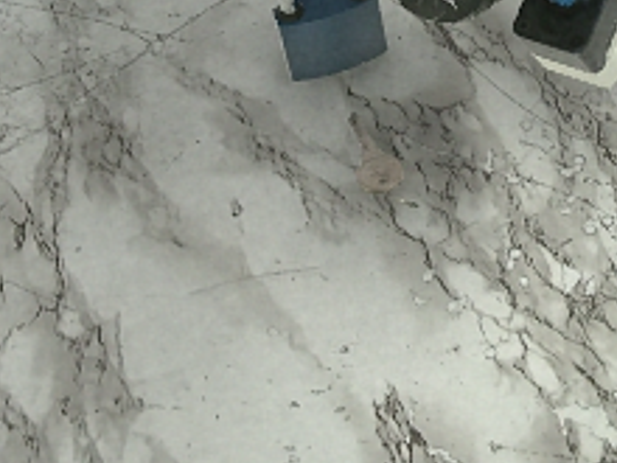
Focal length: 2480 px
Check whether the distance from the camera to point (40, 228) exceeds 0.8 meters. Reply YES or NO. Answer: YES
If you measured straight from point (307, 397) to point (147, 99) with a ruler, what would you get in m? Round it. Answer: The vector from point (307, 397) to point (147, 99) has a length of 0.17 meters.
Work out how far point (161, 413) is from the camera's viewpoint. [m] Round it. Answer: The distance between the lens and point (161, 413) is 0.99 meters.
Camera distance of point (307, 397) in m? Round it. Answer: The camera sees point (307, 397) at a depth of 0.98 meters.
